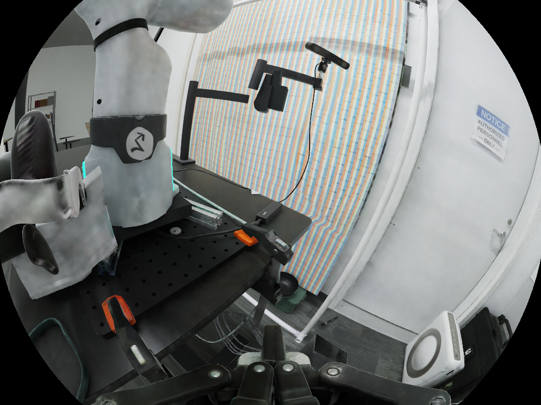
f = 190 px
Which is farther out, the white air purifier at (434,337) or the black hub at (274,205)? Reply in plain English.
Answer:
The white air purifier is further.
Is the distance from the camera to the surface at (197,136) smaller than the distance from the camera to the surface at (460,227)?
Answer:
No
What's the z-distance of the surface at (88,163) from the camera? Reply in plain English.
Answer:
It's about 15.9 cm away.
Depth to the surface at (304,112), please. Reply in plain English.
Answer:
Approximately 88.3 cm.
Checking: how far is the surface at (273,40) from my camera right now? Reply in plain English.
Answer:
It's about 83.3 cm away.
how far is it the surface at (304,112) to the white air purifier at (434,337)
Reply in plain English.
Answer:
Roughly 149.3 cm in a straight line.
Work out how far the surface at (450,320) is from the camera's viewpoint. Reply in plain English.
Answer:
Looks like 58.3 cm.
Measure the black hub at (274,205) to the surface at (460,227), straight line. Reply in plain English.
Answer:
~113.4 cm
